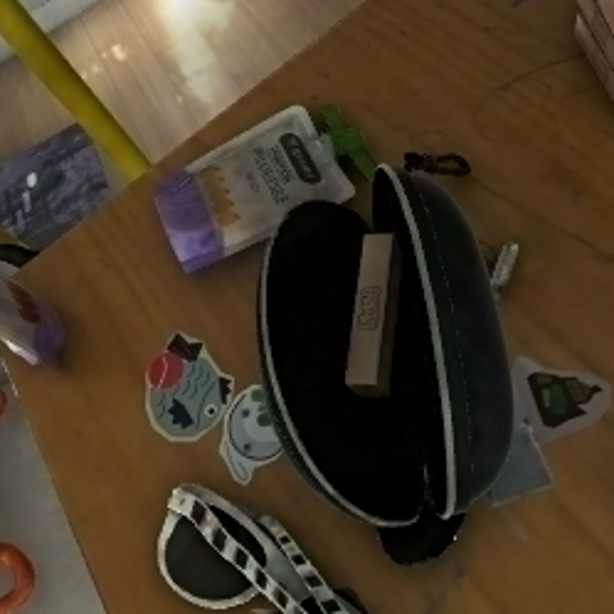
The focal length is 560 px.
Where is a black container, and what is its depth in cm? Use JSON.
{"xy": [467, 393], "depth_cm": 19.4}
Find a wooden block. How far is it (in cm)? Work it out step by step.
Position in the image: (383, 257)
Endpoints: (366, 396), (382, 234)
Size in the image = sqrt((382 - 366)^2 + (396 - 234)^2) = 163 px
Physical size ≈ 7.8 cm
Distance = focal length * physical size / size in the image = 560 * 7.8 / 163 = 26.8 cm
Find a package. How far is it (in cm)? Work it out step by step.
Position in the image: (247, 196)
Endpoints: (164, 226), (332, 147)
Size in the image = sqrt((332 - 164)^2 + (226 - 147)^2) = 186 px
Physical size ≈ 10.9 cm
Distance = focal length * physical size / size in the image = 560 * 10.9 / 186 = 32.8 cm
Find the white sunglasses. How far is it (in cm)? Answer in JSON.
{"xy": [220, 533], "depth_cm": 24.2}
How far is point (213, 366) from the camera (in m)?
0.311
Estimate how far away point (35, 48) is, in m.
0.993
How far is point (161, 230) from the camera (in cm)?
36.4
